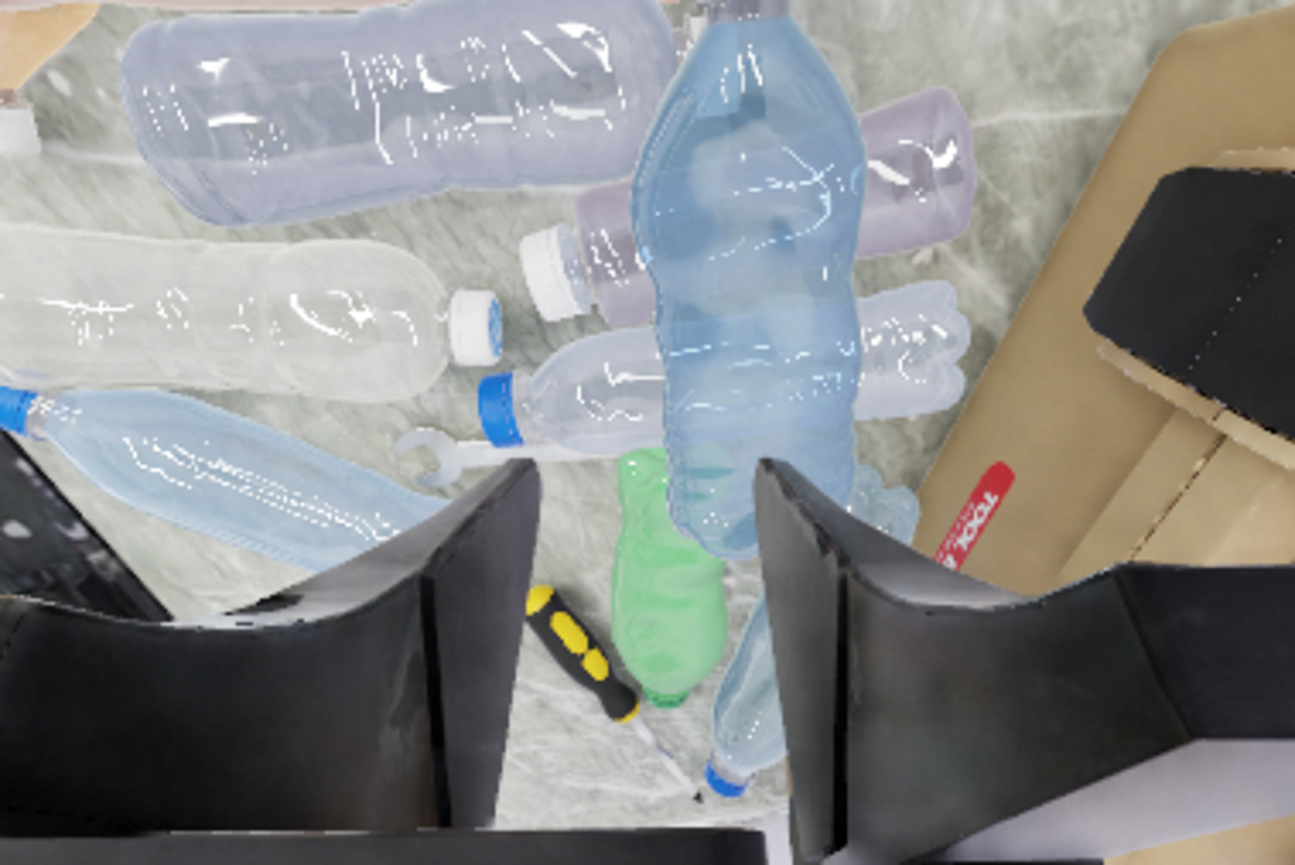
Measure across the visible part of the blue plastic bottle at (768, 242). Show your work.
Physical size ~ 7.7 cm
Opposite edges: (635, 242), (857, 242)
Size in the image = 857 - 635 = 222 px
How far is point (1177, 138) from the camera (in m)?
0.242
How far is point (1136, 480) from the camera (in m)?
0.190
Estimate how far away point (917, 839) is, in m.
0.073
